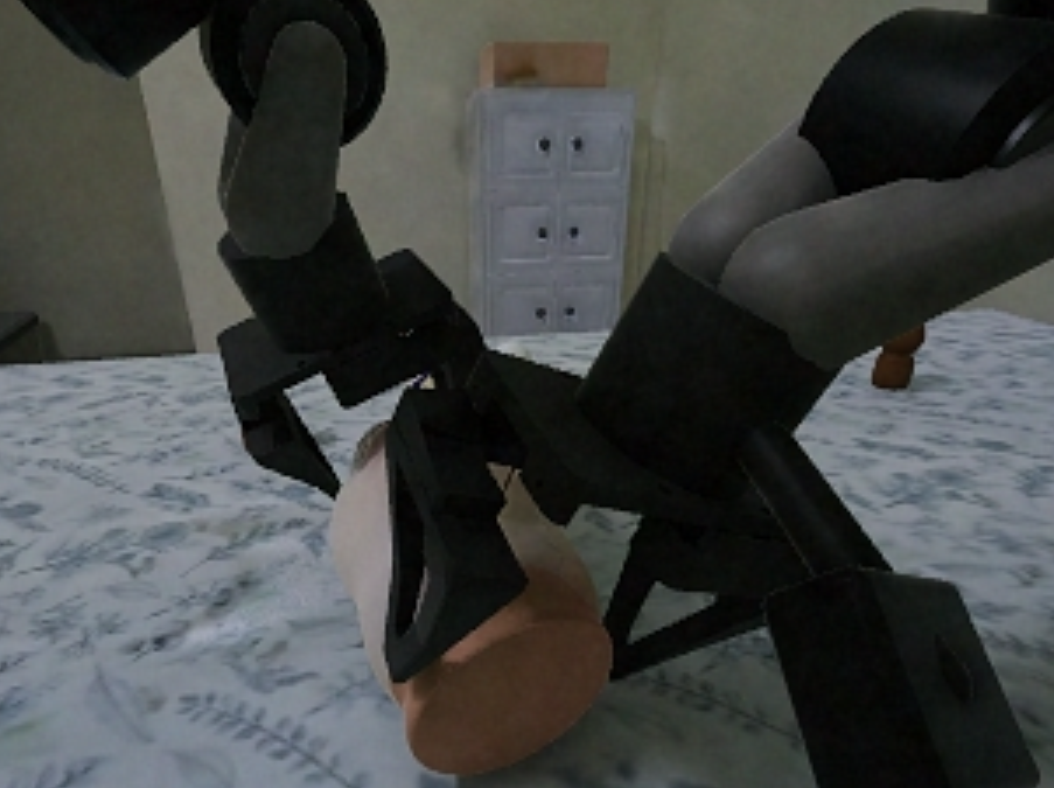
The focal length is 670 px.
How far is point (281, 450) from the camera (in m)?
0.290
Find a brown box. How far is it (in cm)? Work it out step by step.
Position in the image: (537, 71)
Edge pixels: (480, 64), (605, 64)
Size in the image = 605 - 480 = 125 px
True size ~ 28.8 cm
Distance from the camera = focal length * true size / size in the image = 670 * 28.8 / 125 = 154.4 cm
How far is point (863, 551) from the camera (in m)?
0.138
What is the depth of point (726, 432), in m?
0.163
